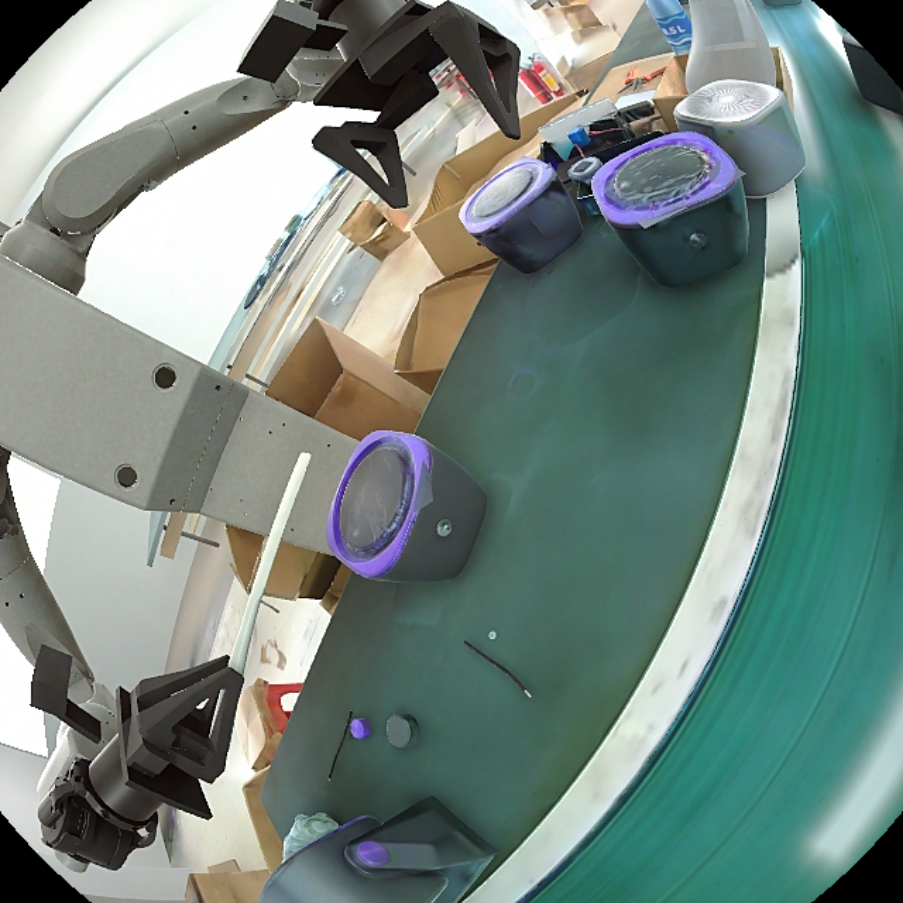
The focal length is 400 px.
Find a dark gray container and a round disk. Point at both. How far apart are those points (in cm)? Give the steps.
Dark gray container: pixel (453, 539), depth ~ 36.9 cm
Round disk: pixel (408, 730), depth ~ 34.4 cm
Offset across the image ~ 21.3 cm
Depth offset = 36.9 - 34.4 = 2.5 cm
Total distance = sqrt(offset across the image**2 + depth offset**2) = sqrt(21.3**2 + 2.5**2) = 21.4 cm
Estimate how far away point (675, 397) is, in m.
0.312
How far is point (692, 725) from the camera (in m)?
0.206
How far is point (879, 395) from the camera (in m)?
0.181
